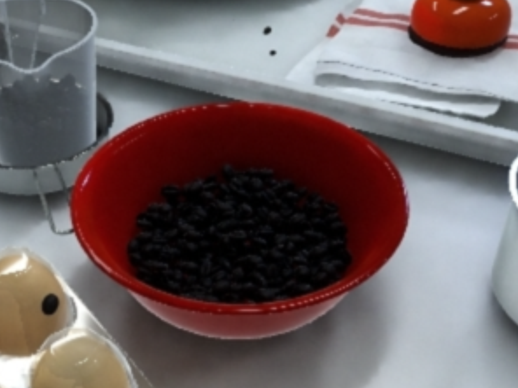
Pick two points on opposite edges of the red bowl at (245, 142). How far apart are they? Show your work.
Physical size ≈ 15.9 cm
Edges: (72, 220), (407, 220)
Size in pixels = 407 − 72 = 335 px
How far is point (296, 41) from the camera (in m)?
0.639
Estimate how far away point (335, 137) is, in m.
0.471
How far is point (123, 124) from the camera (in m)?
0.578
